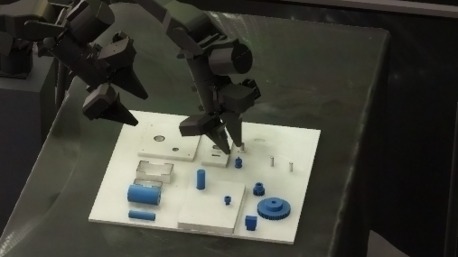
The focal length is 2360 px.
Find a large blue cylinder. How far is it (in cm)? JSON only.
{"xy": [146, 197], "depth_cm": 440.8}
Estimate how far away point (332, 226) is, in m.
4.373
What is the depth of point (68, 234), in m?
4.361
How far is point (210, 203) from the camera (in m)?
4.406
